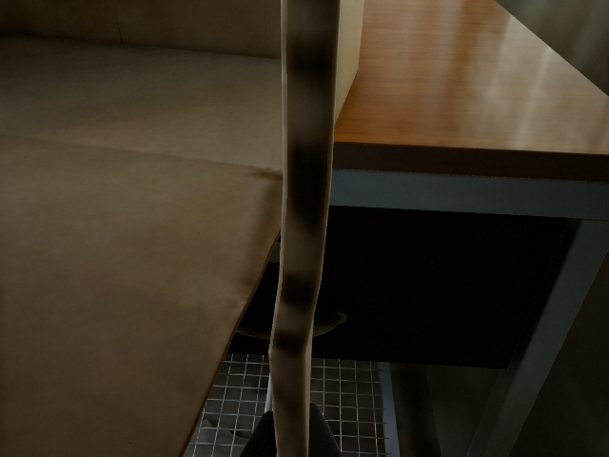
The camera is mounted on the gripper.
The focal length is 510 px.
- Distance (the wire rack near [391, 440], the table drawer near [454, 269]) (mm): 762
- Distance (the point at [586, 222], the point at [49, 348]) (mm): 298
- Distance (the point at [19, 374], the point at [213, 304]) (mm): 58
